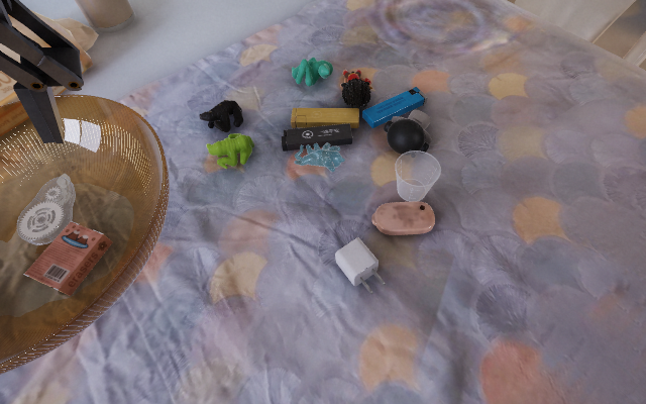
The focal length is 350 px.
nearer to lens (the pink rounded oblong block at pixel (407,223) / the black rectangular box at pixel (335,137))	the pink rounded oblong block
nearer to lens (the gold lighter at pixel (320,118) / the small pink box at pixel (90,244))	the small pink box
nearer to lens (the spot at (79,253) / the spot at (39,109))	the spot at (39,109)
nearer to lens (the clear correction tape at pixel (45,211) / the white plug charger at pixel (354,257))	the white plug charger
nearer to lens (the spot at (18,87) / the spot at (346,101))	the spot at (18,87)
